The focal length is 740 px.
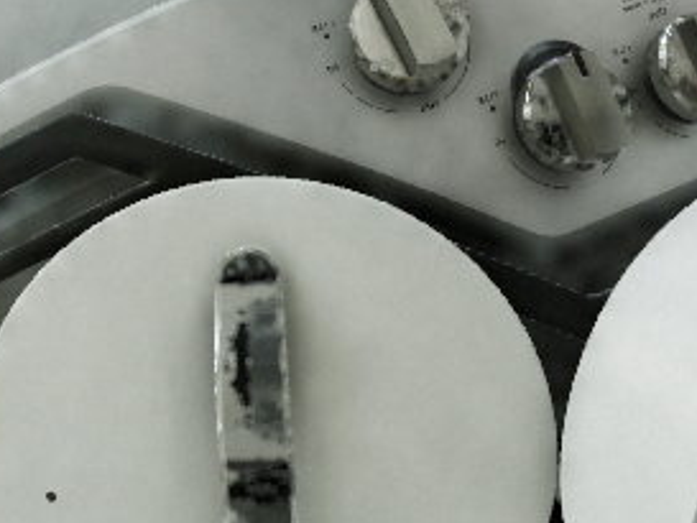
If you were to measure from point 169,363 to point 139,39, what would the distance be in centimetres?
12.9

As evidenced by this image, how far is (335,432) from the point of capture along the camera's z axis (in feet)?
0.75

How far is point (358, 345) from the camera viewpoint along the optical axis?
228 mm

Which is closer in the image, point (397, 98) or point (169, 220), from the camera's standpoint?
point (169, 220)

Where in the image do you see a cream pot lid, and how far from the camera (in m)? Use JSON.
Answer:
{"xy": [200, 414], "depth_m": 0.225}

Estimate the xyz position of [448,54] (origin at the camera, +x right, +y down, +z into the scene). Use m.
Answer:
(0.033, -0.068, 0.237)

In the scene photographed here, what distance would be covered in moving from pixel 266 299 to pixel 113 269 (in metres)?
0.05

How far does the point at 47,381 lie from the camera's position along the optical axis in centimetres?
22.0

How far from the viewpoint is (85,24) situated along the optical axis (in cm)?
27.5

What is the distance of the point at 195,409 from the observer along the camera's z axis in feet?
0.74

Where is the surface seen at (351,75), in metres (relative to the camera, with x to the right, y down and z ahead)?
(0.002, -0.071, 0.274)

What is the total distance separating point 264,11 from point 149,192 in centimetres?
8.8

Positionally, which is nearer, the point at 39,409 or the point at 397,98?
the point at 39,409

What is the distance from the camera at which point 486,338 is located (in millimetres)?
232

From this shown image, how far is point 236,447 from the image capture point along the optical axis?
7.89 inches

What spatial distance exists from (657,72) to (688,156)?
39 millimetres

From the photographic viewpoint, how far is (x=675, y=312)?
184 mm
